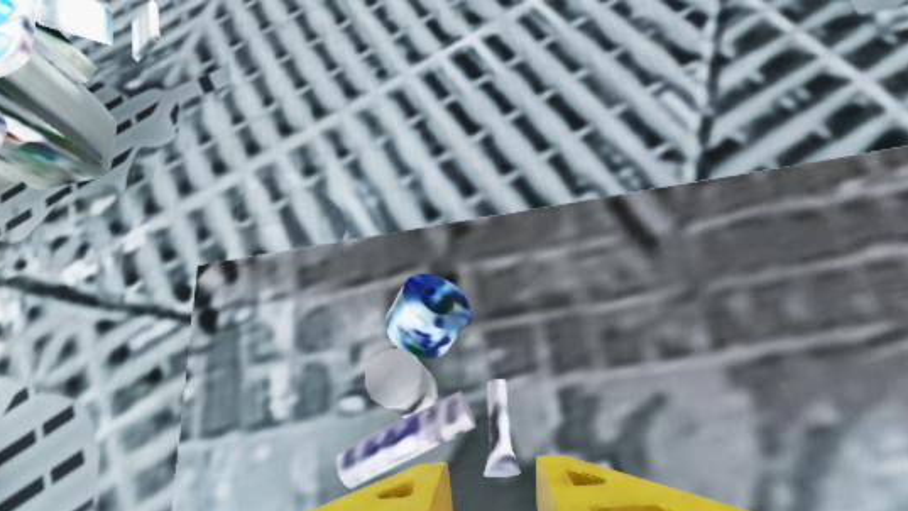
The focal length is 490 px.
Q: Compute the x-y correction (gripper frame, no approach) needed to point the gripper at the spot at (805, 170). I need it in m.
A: 0.088 m to the right, then 0.045 m up.
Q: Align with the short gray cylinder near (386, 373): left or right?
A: Left.
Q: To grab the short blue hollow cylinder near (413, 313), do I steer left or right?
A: Left.
